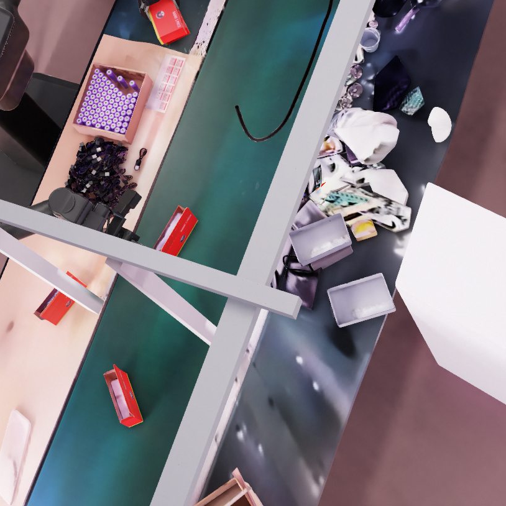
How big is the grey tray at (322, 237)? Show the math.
Actual size ~ 15.8 cm
Edges: (294, 250), (347, 229)
Apparent size = sqrt((347 - 294)**2 + (250 - 229)**2) = 57 px
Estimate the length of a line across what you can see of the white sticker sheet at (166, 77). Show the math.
Actual size ~ 18.4 cm
Edges: (154, 110), (175, 56)
Apparent size = sqrt((175 - 154)**2 + (110 - 56)**2) = 58 px
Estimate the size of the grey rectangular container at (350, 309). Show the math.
Actual size ~ 16.0 cm
Edges: (332, 309), (389, 291)
Apparent size = sqrt((389 - 332)**2 + (309 - 291)**2) = 60 px
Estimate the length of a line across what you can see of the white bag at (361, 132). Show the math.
Actual size ~ 13.1 cm
Edges: (349, 147), (378, 112)
Apparent size = sqrt((378 - 349)**2 + (147 - 112)**2) = 45 px
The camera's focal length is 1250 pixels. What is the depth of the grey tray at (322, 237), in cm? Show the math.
Depth = focal length * actual size / apparent size = 1250 * 15.8 / 57 = 346.5 cm
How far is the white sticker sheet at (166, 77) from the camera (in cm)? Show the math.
Depth = focal length * actual size / apparent size = 1250 * 18.4 / 58 = 396.6 cm
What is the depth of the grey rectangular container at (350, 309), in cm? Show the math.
Depth = focal length * actual size / apparent size = 1250 * 16.0 / 60 = 333.3 cm
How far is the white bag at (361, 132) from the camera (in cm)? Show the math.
Depth = focal length * actual size / apparent size = 1250 * 13.1 / 45 = 363.9 cm
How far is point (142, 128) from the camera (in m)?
3.785
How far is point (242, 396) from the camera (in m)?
3.447
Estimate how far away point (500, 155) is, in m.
4.241
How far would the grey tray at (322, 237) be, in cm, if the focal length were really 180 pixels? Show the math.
Depth = focal length * actual size / apparent size = 180 * 15.8 / 57 = 49.9 cm
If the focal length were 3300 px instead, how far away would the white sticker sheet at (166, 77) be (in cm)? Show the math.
Depth = focal length * actual size / apparent size = 3300 * 18.4 / 58 = 1046.9 cm
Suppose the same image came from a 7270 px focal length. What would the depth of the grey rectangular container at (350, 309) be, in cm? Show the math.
Depth = focal length * actual size / apparent size = 7270 * 16.0 / 60 = 1938.7 cm
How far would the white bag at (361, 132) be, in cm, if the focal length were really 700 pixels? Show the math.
Depth = focal length * actual size / apparent size = 700 * 13.1 / 45 = 203.8 cm
